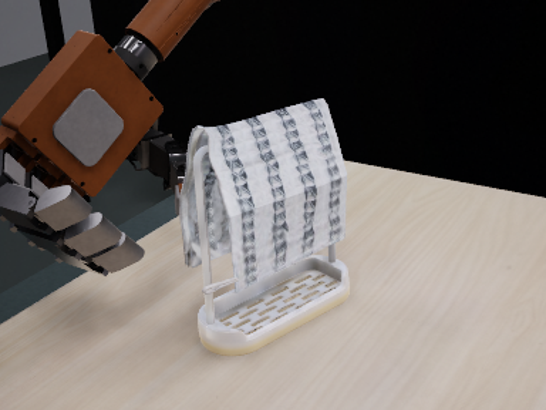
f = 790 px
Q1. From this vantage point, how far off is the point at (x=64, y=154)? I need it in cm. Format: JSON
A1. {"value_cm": 78.0}

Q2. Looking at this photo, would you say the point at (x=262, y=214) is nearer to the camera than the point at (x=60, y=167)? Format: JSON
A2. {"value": true}

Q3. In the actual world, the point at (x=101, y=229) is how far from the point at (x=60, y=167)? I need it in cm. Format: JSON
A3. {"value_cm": 13.6}

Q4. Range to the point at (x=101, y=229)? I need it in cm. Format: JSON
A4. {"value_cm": 67.6}

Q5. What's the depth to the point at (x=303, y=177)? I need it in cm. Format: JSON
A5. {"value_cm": 67.8}

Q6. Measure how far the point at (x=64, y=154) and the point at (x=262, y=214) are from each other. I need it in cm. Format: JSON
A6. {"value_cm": 24.0}

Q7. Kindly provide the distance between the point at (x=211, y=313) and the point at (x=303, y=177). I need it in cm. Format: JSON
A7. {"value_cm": 14.6}

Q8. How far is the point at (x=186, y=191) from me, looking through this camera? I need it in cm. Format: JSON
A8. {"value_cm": 68.2}

